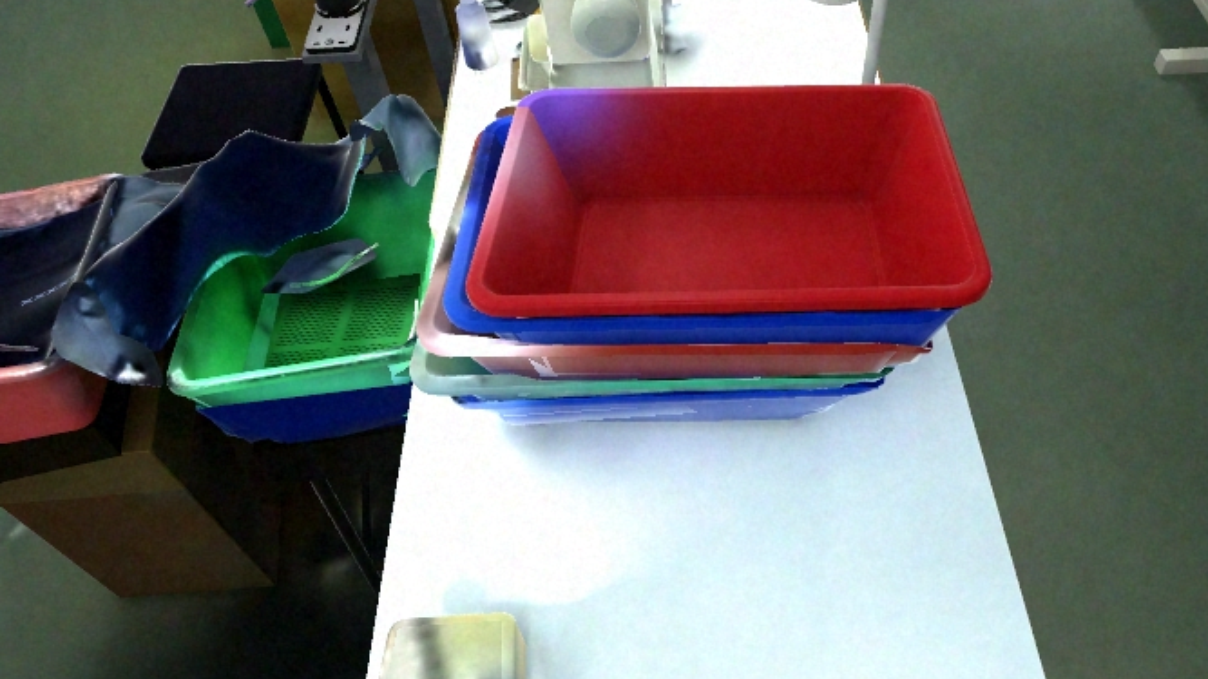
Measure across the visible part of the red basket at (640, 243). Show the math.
Real span ≈ 41.1 cm
Edges: (487, 204), (966, 195)
Apparent span = √((966 - 487)² + (204 - 195)²) = 479 px
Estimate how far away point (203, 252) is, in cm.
116.5
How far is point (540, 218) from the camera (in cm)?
88.4
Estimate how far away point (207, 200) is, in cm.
117.7
